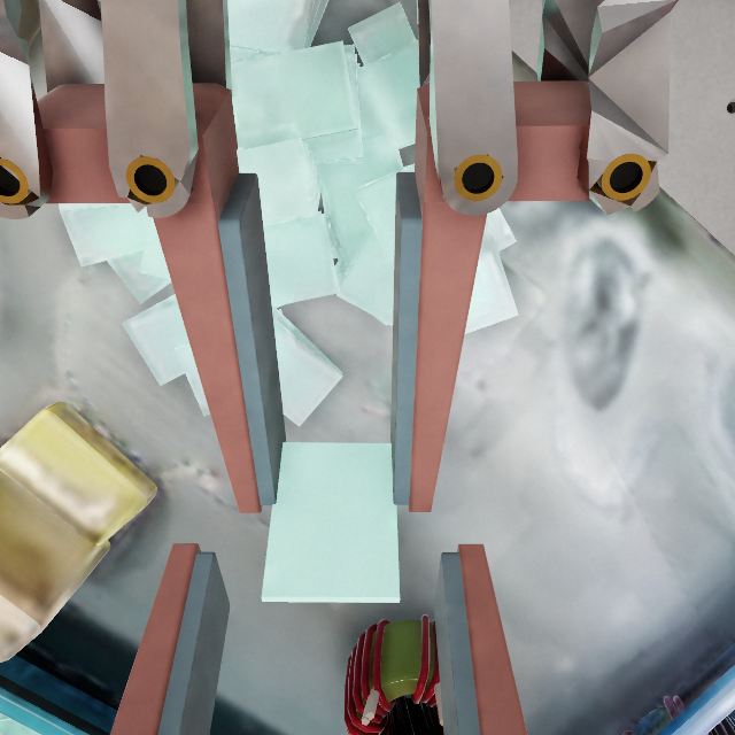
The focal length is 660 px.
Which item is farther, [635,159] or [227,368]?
[227,368]

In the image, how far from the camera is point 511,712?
93 millimetres

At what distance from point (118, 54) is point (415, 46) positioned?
0.143m

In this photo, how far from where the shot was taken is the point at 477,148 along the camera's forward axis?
80 millimetres

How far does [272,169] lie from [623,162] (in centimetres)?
12.9

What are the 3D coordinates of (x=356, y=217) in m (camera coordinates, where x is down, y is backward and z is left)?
(-0.046, -0.205, 0.003)

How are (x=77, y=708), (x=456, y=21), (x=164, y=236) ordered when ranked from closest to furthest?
(x=456, y=21) < (x=164, y=236) < (x=77, y=708)

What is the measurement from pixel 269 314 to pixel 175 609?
0.169 ft

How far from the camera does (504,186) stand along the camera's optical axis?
0.083 m

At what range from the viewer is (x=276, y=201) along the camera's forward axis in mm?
194

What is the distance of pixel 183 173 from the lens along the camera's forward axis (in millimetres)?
82

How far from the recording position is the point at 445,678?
108 millimetres

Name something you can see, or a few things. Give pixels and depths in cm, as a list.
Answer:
- green spacer [335, 533]: 12.3 cm

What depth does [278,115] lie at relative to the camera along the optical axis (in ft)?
0.629

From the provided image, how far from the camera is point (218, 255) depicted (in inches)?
3.72

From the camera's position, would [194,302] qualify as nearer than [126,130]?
No

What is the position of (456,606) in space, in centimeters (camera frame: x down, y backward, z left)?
(3.8, -10.6, -1.4)

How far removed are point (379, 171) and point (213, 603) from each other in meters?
0.137
